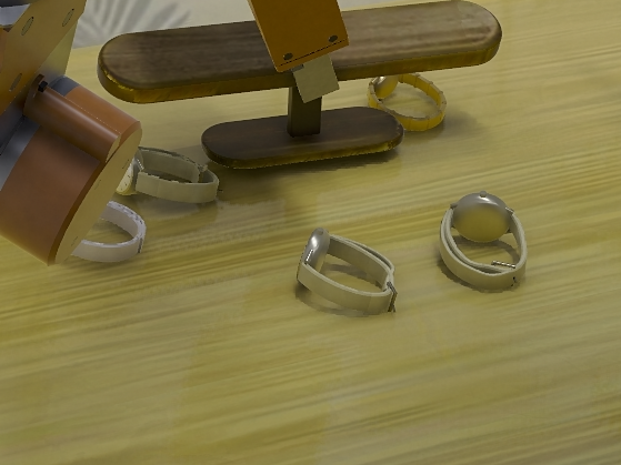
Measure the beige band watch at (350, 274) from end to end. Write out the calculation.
True size ~ 5.6 cm
Edge pixels: (302, 254), (396, 294)
Size in the image = sqrt((396 - 302)**2 + (294 - 254)**2) = 102 px
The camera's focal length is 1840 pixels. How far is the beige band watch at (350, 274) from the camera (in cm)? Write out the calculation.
Depth = focal length * true size / size in the image = 1840 * 5.6 / 102 = 101.0 cm
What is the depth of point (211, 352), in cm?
96.4
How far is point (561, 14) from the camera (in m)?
1.374
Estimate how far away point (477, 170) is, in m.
1.153
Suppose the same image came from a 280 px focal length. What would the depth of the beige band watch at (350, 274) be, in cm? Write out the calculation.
Depth = focal length * true size / size in the image = 280 * 5.6 / 102 = 15.4 cm
